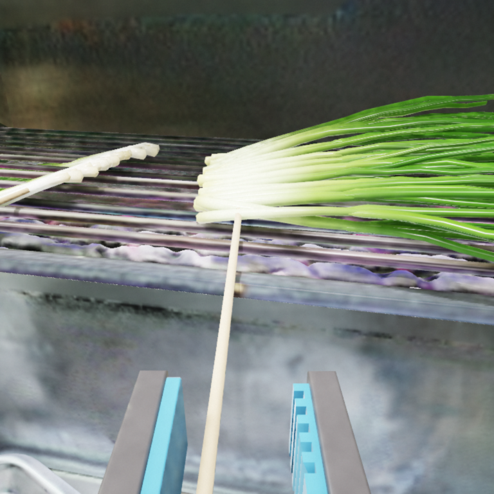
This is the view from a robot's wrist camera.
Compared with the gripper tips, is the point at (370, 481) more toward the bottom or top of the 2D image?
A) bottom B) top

A) bottom

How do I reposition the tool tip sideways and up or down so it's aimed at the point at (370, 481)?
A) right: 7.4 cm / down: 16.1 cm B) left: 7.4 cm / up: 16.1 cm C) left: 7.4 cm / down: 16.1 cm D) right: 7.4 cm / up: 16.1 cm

A) right: 7.4 cm / down: 16.1 cm

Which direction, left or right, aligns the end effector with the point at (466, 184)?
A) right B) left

A) right

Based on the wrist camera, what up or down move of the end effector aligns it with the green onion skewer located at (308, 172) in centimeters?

up: 0.6 cm

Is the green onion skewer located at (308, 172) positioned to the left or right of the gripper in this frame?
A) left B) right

B) right

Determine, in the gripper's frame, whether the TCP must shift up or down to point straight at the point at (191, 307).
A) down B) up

A) down

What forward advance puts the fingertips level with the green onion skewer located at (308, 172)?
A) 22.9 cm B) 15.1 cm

B) 15.1 cm

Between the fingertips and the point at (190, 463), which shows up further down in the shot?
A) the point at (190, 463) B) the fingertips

A) the point at (190, 463)

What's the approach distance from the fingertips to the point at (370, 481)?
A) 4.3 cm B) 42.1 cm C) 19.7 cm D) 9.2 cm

D) 9.2 cm

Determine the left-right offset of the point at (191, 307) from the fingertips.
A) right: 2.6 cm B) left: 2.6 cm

B) left: 2.6 cm

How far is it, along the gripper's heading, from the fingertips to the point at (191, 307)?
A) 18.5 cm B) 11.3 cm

B) 11.3 cm

